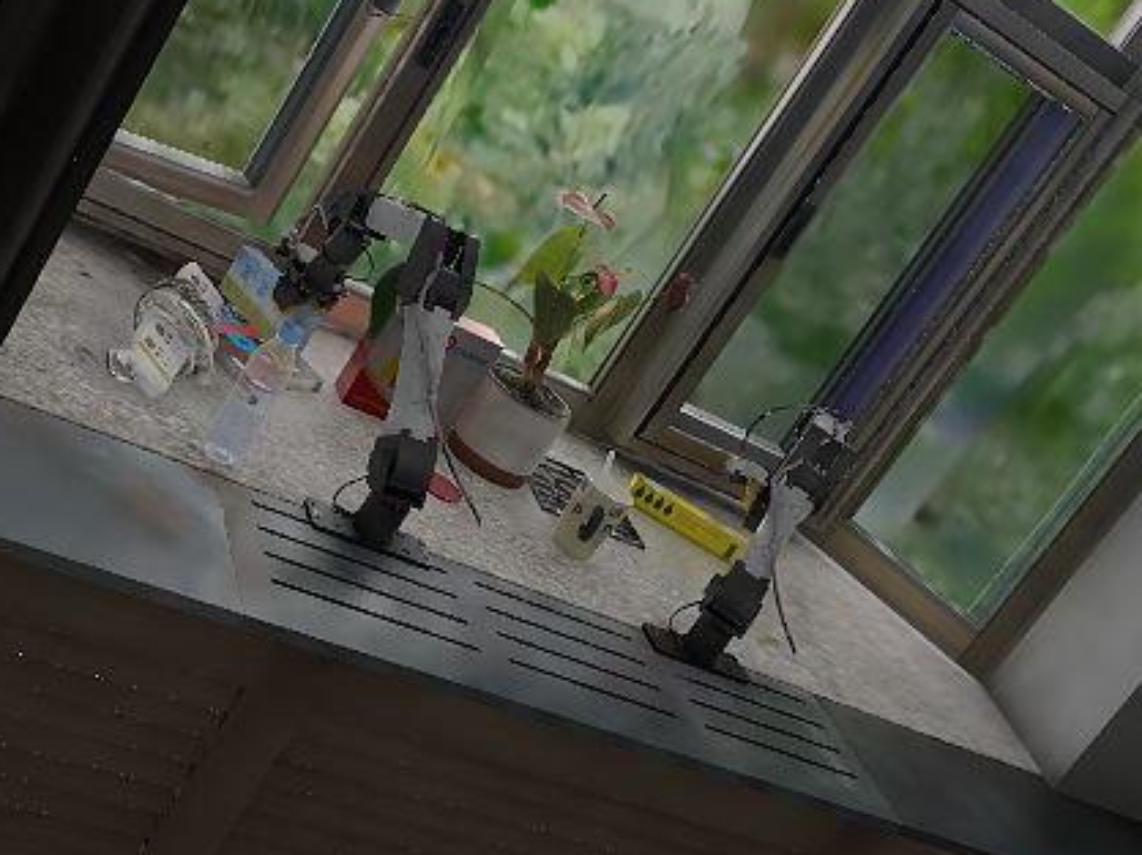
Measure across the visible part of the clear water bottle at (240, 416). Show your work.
Actual size: about 19.1 cm
Edges: (216, 458), (285, 342)
Size in the image = sqrt((285 - 216)^2 + (458 - 342)^2) = 135 px
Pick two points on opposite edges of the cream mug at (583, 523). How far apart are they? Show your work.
Actual size: about 15.2 cm
Edges: (562, 552), (616, 481)
Size in the image = sqrt((616 - 562)^2 + (552 - 481)^2) = 89 px
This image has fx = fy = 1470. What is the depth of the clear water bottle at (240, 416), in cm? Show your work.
Depth = focal length * actual size / size in the image = 1470 * 19.1 / 135 = 208.0 cm
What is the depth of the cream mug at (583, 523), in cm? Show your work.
Depth = focal length * actual size / size in the image = 1470 * 15.2 / 89 = 251.1 cm
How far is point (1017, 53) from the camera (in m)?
2.790
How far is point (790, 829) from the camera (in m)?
2.194
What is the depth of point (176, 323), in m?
2.144
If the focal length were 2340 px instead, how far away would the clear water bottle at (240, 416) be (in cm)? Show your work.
Depth = focal length * actual size / size in the image = 2340 * 19.1 / 135 = 331.1 cm
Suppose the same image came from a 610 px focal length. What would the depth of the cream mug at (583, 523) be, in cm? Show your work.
Depth = focal length * actual size / size in the image = 610 * 15.2 / 89 = 104.2 cm
